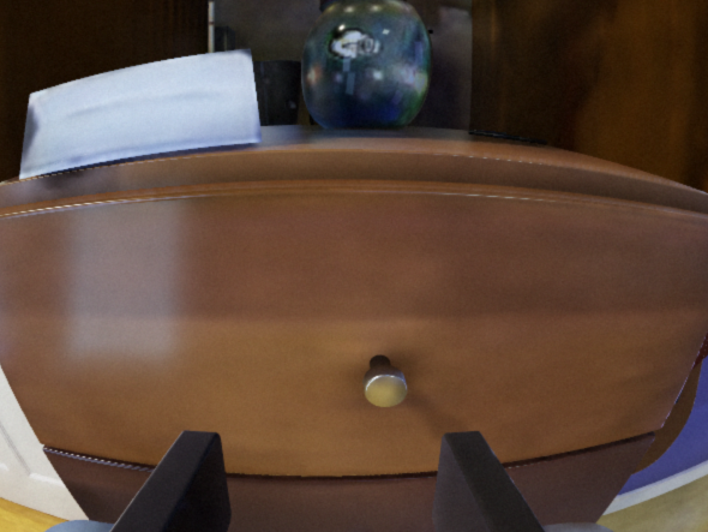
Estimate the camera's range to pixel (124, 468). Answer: 14.9 cm.
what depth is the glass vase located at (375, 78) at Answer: 22.9 cm.
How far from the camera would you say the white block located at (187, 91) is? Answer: 12.5 cm.
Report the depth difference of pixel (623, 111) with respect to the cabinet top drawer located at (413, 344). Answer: 6.7 cm.
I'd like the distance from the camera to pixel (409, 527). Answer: 17.6 cm.
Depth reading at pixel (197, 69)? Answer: 12.6 cm.
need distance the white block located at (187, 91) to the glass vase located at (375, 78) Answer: 13.9 cm.
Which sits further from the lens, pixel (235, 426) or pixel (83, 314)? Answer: Pixel (235, 426).
